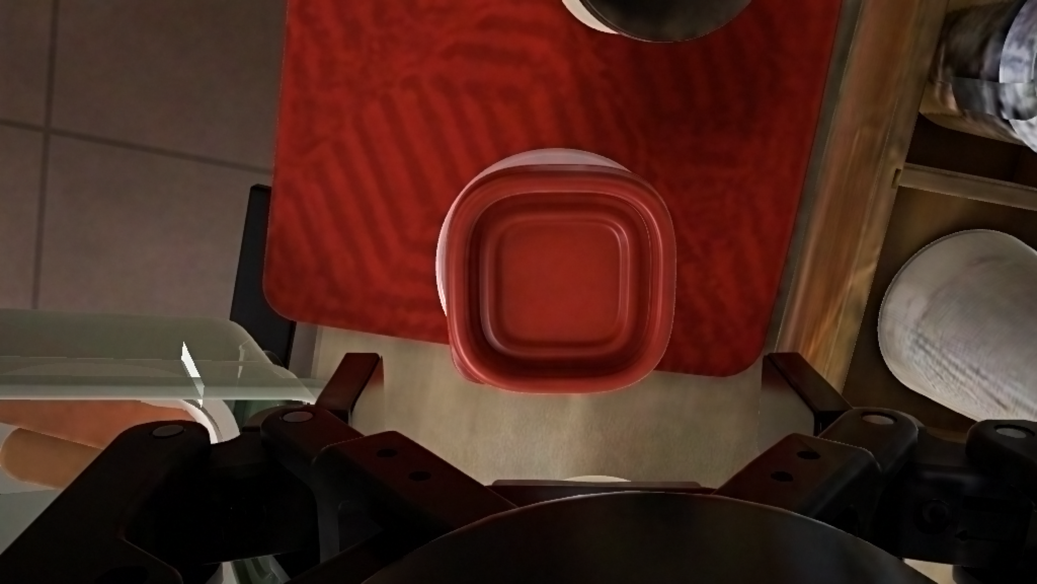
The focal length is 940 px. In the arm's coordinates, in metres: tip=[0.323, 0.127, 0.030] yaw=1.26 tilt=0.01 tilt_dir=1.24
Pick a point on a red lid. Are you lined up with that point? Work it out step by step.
Red lid: at (556, 324)
Where the gripper would land: (555, 297)
Error right in the image ~ 0.001 m
Error up in the image ~ -0.009 m
Image right, in the arm's axes = (cos(yaw), sin(yaw)) = (cos(1.26), sin(1.26)) = (0.306, 0.952)
Image up, in the arm's axes = (-sin(yaw), cos(yaw)) = (-0.952, 0.306)
Move = error right * image right + error up * image up = 0.001 * (0.306, 0.952) + (-0.009) * (-0.952, 0.306) = (0.009, -0.002) m
Goal = tip + move = (0.323, 0.127) + (0.009, -0.002) = (0.332, 0.125) m
Distance to move = sqrt(0.009**2 + (-0.002)**2) = 0.009 m
Lined up (within 0.02 m)? 0.009 < 0.02, so yes
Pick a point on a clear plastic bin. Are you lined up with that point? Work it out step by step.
Clear plastic bin: at (100, 343)
Where the gripper would land: (555, 297)
Error right in the image ~ -0.162 m
Error up in the image ~ -0.032 m
Image right, in the arm's axes = (cos(yaw), sin(yaw)) = (cos(1.26), sin(1.26)) = (0.306, 0.952)
Image up, in the arm's axes = (-sin(yaw), cos(yaw)) = (-0.952, 0.306)
Move = error right * image right + error up * image up = -0.162 * (0.306, 0.952) + (-0.032) * (-0.952, 0.306) = (-0.019, -0.164) m
Goal = tip + move = (0.323, 0.127) + (-0.019, -0.164) = (0.304, -0.037) m
Distance to move = sqrt((-0.019)**2 + (-0.164)**2) = 0.165 m
Lined up (within 0.02 m)? 0.165 >= 0.02, so no
